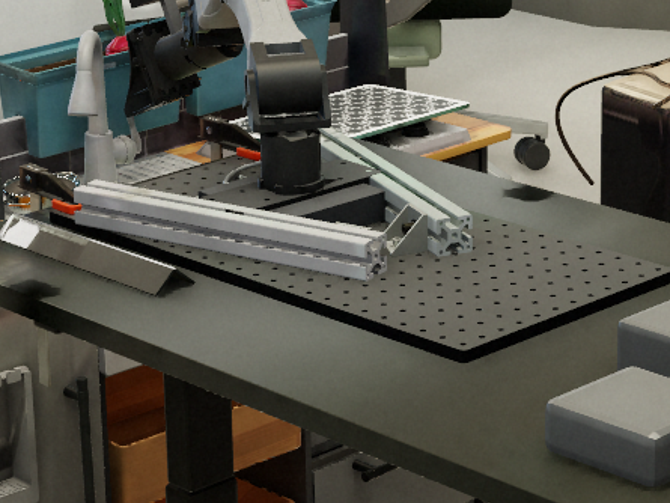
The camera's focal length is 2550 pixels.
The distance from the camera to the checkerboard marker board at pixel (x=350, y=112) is 11.3 ft.
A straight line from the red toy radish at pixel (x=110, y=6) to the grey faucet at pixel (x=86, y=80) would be 0.7 ft long.
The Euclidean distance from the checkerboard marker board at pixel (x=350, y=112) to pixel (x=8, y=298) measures 3.3 ft.
